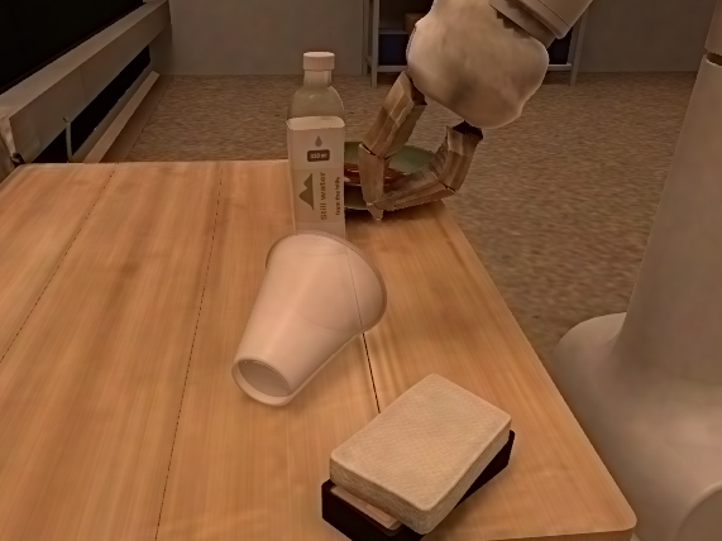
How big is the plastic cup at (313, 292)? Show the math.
Physical span ≈ 13.8 cm
Edge pixels: (232, 365), (361, 251)
Apparent span = √((361 - 232)² + (365 - 251)²) = 172 px
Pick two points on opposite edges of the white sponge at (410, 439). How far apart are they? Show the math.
Physical span ≈ 7.4 cm
Edge pixels: (379, 414), (469, 487)
Apparent span = √((469 - 379)² + (487 - 414)²) = 116 px
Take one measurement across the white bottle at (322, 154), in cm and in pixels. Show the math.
Physical span ≈ 5.8 cm
Edge pixels: (288, 154), (343, 154)
Apparent span = 343 - 288 = 55 px
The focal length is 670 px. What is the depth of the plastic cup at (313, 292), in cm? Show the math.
Distance = focal length × physical span / apparent span = 670 × 13.8 / 172 = 53.8 cm
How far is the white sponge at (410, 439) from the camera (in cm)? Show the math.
Distance = focal length × physical span / apparent span = 670 × 7.4 / 116 = 42.7 cm
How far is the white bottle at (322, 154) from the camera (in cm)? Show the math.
Distance = focal length × physical span / apparent span = 670 × 5.8 / 55 = 70.7 cm
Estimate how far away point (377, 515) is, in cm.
38.6
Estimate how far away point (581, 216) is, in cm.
213.6
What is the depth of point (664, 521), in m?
0.744
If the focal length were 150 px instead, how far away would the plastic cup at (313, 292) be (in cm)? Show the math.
Distance = focal length × physical span / apparent span = 150 × 13.8 / 172 = 12.0 cm
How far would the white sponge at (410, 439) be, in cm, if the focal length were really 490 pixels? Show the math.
Distance = focal length × physical span / apparent span = 490 × 7.4 / 116 = 31.3 cm
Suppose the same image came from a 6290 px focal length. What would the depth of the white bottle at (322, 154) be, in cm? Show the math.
Distance = focal length × physical span / apparent span = 6290 × 5.8 / 55 = 663.3 cm
